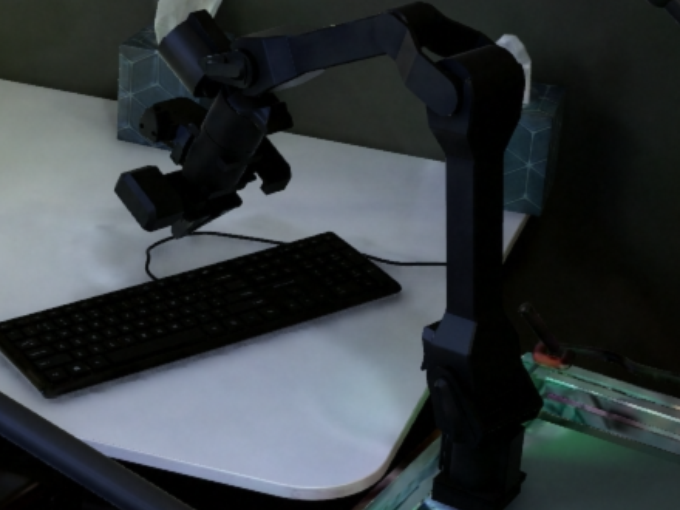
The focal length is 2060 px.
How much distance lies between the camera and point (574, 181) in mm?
2576

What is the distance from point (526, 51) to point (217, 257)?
0.452 metres

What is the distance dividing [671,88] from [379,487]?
77.7 cm

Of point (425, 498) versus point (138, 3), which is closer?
point (425, 498)

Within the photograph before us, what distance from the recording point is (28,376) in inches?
79.41

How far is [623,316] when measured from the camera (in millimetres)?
2632

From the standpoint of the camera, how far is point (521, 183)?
2.455 meters

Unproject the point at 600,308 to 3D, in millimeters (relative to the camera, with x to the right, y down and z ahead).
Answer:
(333, 68, 2637)

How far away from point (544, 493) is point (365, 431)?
20.5 cm

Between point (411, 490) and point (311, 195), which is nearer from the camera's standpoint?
point (411, 490)

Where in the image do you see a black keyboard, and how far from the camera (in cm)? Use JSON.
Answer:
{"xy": [308, 268], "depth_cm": 225.3}

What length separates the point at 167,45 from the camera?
6.432ft

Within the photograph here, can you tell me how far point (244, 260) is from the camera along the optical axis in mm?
2251

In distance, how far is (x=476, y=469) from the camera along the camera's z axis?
1.819m

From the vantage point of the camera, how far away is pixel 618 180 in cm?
255.8

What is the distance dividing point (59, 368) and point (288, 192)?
53.6 cm

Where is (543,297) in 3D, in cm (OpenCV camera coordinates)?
(26.2, 5.5, 265.5)

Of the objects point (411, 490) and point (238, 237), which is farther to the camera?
point (238, 237)
